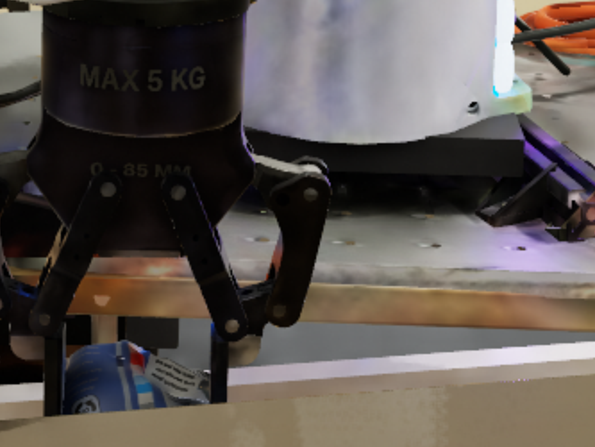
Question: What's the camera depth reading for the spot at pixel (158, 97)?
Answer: Close to 100.8 cm.

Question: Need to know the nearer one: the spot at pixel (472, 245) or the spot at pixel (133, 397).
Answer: the spot at pixel (133, 397)

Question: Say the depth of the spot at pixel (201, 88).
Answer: The camera is 101.4 cm from the spot at pixel (201, 88).

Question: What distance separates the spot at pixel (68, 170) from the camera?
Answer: I'd say 104.2 cm.

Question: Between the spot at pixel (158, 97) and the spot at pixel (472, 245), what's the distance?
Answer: It's about 35.0 cm.

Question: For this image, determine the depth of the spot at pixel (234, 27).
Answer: Looks like 102.1 cm.

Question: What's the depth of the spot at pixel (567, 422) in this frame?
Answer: The depth is 103.0 cm.

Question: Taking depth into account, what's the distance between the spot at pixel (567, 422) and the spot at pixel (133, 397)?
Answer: Around 16.4 cm, point to point.

